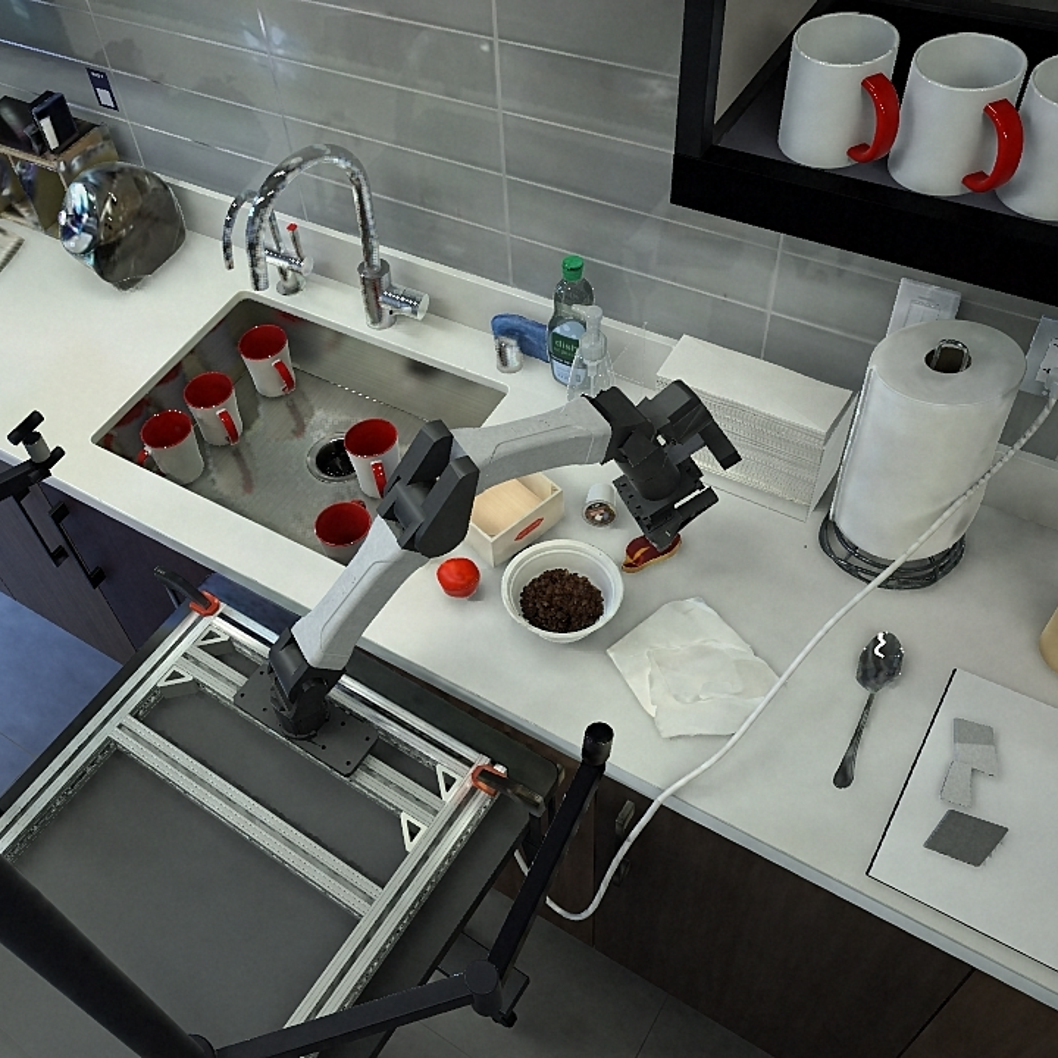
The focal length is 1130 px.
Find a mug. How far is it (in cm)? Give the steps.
Location: (936, 127)
Edge pixels: (902, 101), (1022, 130)
Size in the image = √((1022 - 902)² + (130 - 101)²) = 123 px
Physical size ≈ 9.5 cm
Depth = focal length · physical size / size in the image = 1130 · 9.5 / 123 = 87.3 cm
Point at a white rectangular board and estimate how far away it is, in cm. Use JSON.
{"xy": [1017, 783], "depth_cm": 127.9}
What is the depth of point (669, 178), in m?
1.456
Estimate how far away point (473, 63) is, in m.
1.507
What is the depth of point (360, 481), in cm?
189.9
